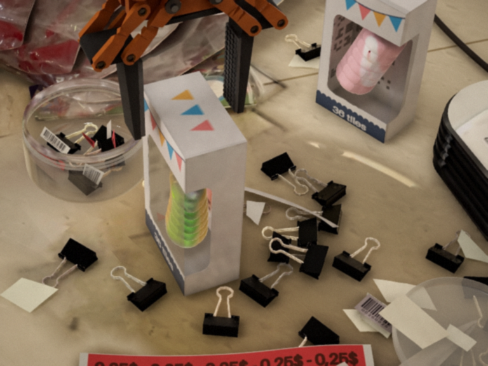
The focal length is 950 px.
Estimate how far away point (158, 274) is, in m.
0.712
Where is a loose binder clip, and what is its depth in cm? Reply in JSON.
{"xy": [81, 251], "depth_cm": 71.4}
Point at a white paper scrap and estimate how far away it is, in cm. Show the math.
Position in the image: (408, 310)
Edge pixels: (390, 303), (435, 341)
Size in the image = sqrt((435 - 390)^2 + (341 - 303)^2) = 59 px
Actual size: about 4.0 cm
Depth = focal length * actual size / size in the image = 950 * 4.0 / 59 = 64.4 cm
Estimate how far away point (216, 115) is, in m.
0.631
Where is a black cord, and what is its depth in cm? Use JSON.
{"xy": [451, 37], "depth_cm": 94.1}
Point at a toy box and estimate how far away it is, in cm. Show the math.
Position in the image: (206, 250)
Edge pixels: (192, 72), (200, 290)
Size in the image = sqrt((200 - 192)^2 + (290 - 72)^2) = 218 px
Actual size: about 16.0 cm
Depth = focal length * actual size / size in the image = 950 * 16.0 / 218 = 69.7 cm
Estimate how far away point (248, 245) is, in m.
0.737
